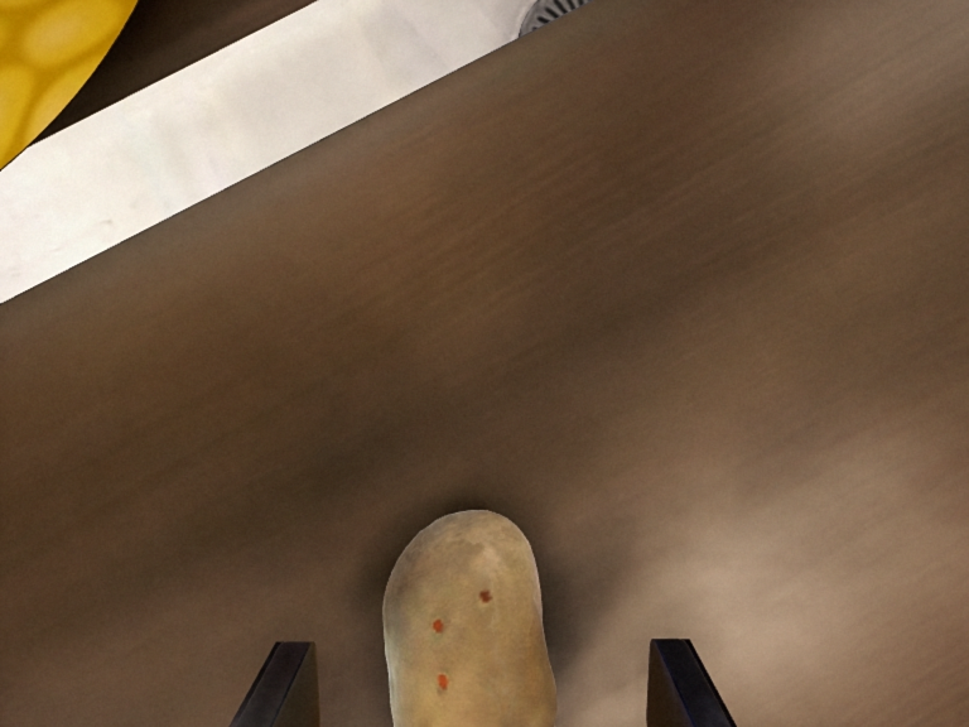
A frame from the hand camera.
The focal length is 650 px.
Tell me how the hand must move, in its own frame, to be at pixel [924, 193]. Use inches. Round it. Number only. Use signs: + is right and down and forward. 5, -4, 2
which way to nudge the arm for pixel [184, 605], left or right left
Please say if pixel [647, 200] is on the left or right of the tool. right
